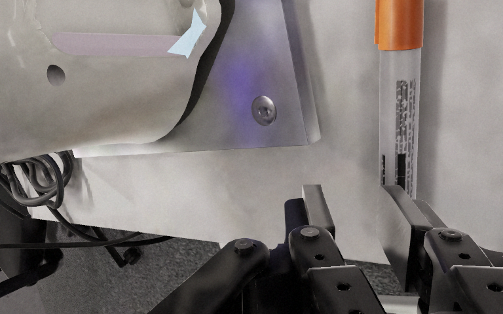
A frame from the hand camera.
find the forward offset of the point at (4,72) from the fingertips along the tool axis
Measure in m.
0.032 metres forward.
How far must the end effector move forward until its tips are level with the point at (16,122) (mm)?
Roughly 39 millimetres.
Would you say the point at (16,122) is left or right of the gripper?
Going by the photo, left.
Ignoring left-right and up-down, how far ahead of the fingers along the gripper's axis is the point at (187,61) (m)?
0.099 metres ahead.
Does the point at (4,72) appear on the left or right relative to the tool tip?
The answer is left.
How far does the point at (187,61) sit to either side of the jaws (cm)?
For the point at (187,61): 7.6 centimetres to the left.
